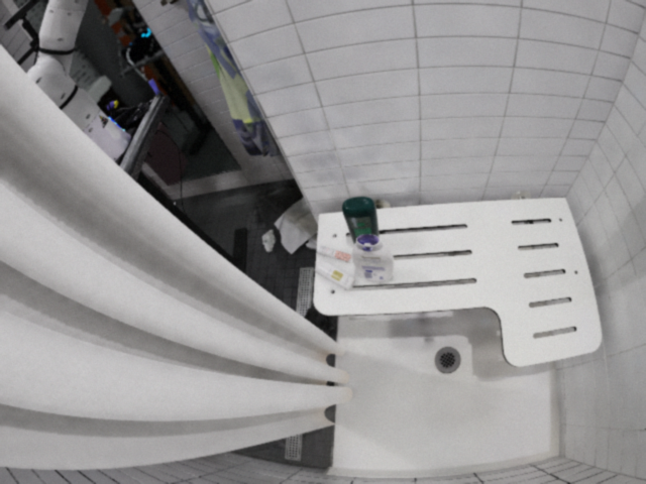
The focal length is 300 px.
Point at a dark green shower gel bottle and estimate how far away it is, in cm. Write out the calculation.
Location: (358, 214)
Endpoints: (346, 222), (377, 214)
Span in the image = sqrt((377 - 346)**2 + (222 - 214)**2) = 32 px
Physical span ~ 8.3 cm
Depth = focal length * physical span / span in the image = 300 * 8.3 / 32 = 77.8 cm
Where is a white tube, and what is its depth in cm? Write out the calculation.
Location: (335, 275)
Endpoints: (316, 265), (353, 285)
Span in the image = sqrt((353 - 316)**2 + (285 - 265)**2) = 42 px
Physical span ~ 12.4 cm
Depth = focal length * physical span / span in the image = 300 * 12.4 / 42 = 88.6 cm
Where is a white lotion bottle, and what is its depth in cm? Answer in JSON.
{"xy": [377, 261], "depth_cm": 74.2}
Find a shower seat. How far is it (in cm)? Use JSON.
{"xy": [503, 264], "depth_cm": 76.3}
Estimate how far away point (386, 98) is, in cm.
62.4
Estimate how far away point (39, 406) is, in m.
0.11
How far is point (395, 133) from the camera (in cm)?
71.7
